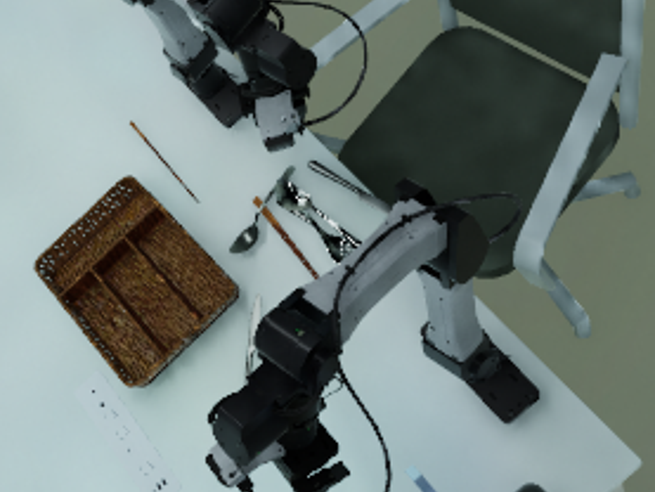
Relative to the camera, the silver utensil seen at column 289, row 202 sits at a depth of 1.8 m.
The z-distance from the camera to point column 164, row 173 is 1.9 m.
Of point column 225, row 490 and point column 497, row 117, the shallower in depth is point column 225, row 490.
